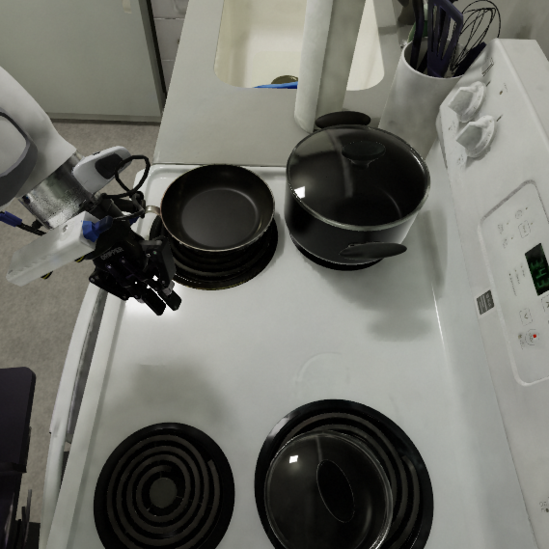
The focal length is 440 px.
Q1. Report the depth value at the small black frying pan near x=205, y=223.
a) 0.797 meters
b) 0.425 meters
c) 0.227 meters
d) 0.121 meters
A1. a) 0.797 meters

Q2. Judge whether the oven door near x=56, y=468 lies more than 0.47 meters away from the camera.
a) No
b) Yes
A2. b) Yes

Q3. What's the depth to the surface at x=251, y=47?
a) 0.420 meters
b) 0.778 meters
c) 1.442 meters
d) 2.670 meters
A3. c) 1.442 meters

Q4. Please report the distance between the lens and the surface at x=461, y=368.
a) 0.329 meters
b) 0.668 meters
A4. b) 0.668 meters

